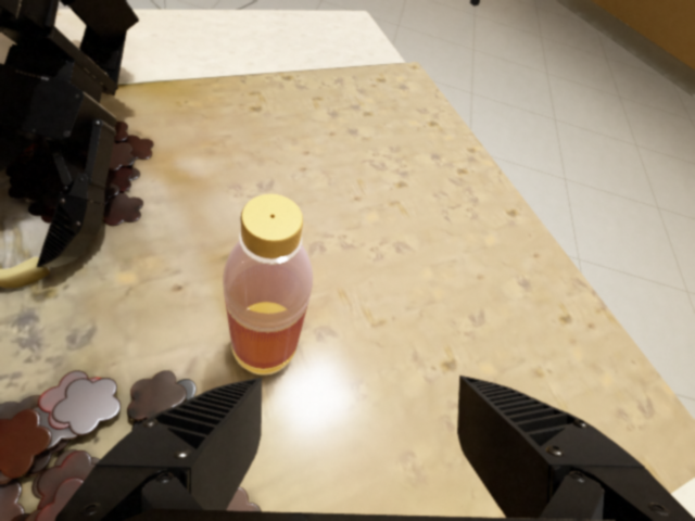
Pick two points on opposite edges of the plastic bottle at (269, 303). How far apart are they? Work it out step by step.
Real span ~ 5.0 cm
Endpoints: (224, 298), (307, 308)
Span in the image = sqrt((307 - 224)**2 + (308 - 298)**2) = 84 px
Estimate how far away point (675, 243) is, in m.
1.463
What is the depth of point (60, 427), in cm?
26.6
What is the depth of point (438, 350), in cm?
37.0
